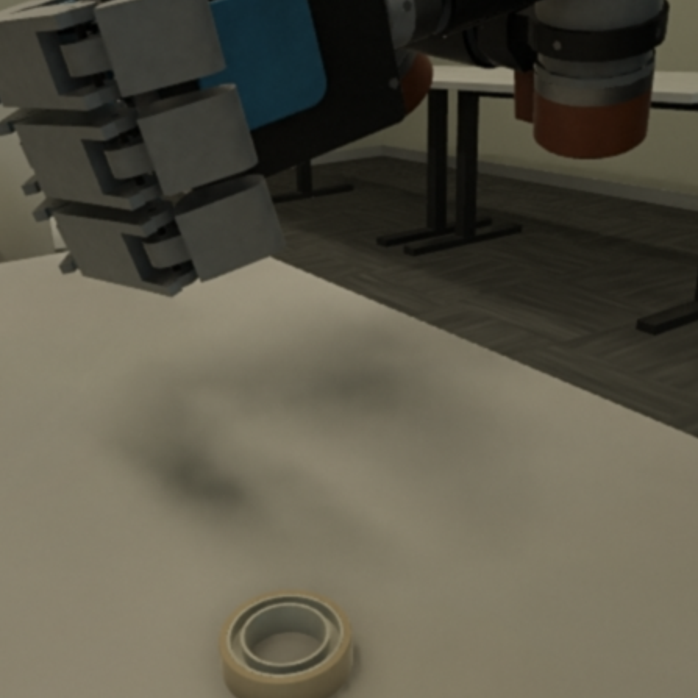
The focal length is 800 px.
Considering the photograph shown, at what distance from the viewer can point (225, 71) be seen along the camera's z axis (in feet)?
1.08

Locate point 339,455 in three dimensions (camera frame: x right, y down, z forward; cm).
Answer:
(-0.4, 4.9, 37.1)

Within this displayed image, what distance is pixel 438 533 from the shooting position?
1.025 feet

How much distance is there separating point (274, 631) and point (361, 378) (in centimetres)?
20.5

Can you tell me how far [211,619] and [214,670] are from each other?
24 millimetres

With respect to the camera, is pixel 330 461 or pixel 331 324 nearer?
pixel 330 461

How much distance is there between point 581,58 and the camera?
1.436ft

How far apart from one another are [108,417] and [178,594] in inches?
6.09

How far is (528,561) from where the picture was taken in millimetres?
295

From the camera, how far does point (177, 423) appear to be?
0.41 meters

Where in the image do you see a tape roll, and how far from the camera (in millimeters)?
(250, 683), 231 millimeters

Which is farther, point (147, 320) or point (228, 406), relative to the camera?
point (147, 320)

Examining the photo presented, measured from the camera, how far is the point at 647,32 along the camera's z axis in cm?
42.9

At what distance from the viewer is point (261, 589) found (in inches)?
11.19

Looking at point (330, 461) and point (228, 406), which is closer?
point (330, 461)

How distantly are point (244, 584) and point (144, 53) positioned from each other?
0.592ft

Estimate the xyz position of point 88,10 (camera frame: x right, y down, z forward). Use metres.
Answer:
(-0.073, -0.094, 0.220)

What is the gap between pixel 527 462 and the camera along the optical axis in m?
0.36
